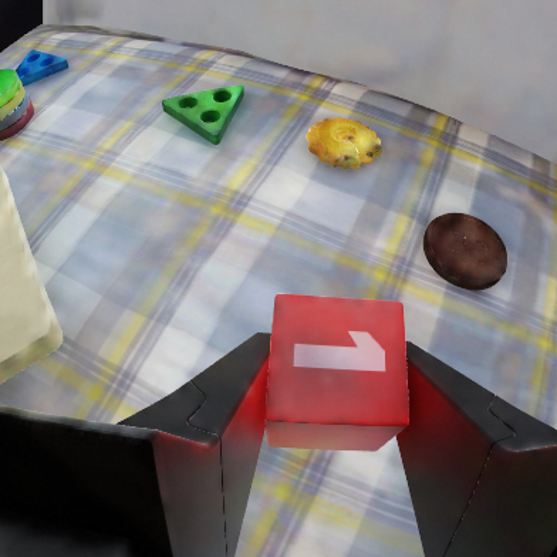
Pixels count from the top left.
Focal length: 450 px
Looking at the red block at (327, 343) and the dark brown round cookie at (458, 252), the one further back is the dark brown round cookie.
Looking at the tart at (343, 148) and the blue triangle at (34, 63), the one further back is the blue triangle.
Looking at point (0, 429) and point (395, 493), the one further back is point (395, 493).
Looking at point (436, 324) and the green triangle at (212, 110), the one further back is the green triangle at (212, 110).
